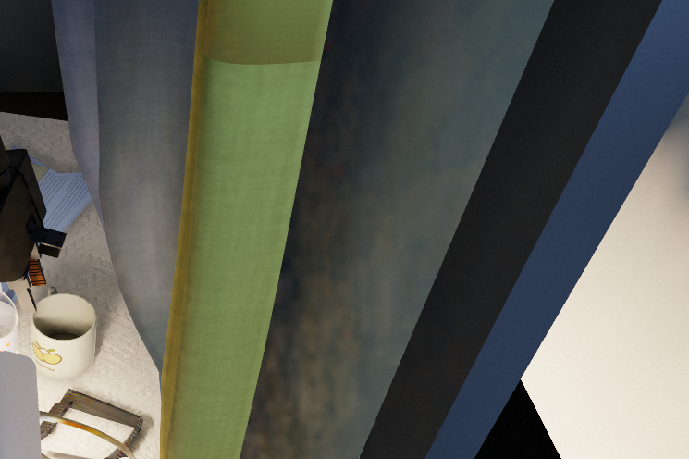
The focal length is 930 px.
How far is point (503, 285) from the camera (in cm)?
52.7
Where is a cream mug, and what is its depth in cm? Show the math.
Position in the image: (57, 359)
Opposite edges: (60, 379), (65, 293)
Apparent size = sqrt((65 - 60)^2 + (379 - 293)^2) = 86 px
Physical size ≈ 11.8 cm
Depth = focal length * physical size / apparent size = 930 * 11.8 / 86 = 127.6 cm
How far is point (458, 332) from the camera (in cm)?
58.3
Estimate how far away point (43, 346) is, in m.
1.235
